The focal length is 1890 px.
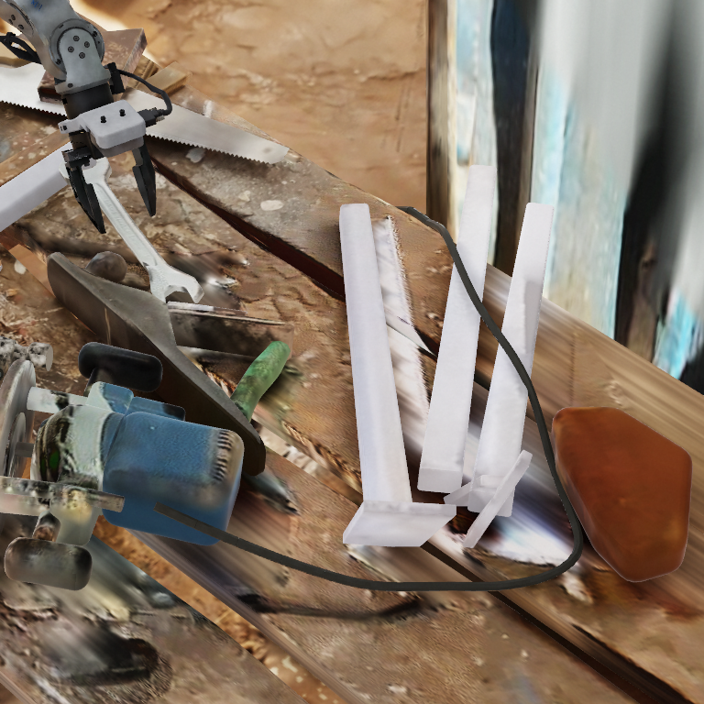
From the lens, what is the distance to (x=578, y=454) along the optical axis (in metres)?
1.693

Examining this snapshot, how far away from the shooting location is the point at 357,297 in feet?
6.052

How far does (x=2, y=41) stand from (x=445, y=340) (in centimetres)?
54.0

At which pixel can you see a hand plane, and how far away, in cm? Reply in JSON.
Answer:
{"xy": [122, 325], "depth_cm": 179.6}

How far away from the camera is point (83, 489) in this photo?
1592mm

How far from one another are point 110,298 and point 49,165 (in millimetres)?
252

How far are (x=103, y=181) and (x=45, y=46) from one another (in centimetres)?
16.2

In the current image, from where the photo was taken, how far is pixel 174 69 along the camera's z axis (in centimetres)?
213.7

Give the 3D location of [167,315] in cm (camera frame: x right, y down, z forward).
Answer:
(-17.5, -3.4, 179.2)

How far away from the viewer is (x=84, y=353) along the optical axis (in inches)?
67.84

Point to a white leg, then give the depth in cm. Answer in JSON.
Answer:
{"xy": [383, 467], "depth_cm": 167.6}

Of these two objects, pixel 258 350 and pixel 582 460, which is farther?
pixel 258 350

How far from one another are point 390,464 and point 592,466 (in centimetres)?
18.0

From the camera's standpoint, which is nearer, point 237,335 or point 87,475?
point 87,475

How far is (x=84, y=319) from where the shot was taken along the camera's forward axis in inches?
73.08

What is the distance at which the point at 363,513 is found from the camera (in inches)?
63.44

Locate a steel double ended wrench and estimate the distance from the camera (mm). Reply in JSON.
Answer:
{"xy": [137, 240], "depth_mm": 1870}

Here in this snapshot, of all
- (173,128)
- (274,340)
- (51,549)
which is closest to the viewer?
(51,549)

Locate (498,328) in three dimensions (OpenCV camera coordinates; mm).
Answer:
(139, -22, 1799)

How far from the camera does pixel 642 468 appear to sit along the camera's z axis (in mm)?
1683
